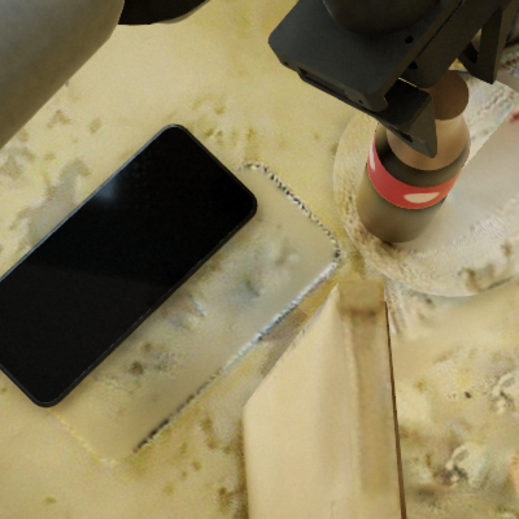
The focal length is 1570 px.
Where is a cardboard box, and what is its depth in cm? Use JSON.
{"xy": [305, 417], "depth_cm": 81.8}
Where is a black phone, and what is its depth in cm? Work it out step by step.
Location: (44, 330)
Opposite edges: (0, 369), (219, 159)
Size in pixels = sqrt((219 - 0)^2 + (369 - 159)^2) = 303 px
Real size: about 17.9 cm
Depth = focal length * real size / size in pixels = 1570 * 17.9 / 303 = 92.7 cm
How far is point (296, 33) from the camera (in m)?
0.680
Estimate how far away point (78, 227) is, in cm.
93.6
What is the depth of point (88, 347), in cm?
92.2
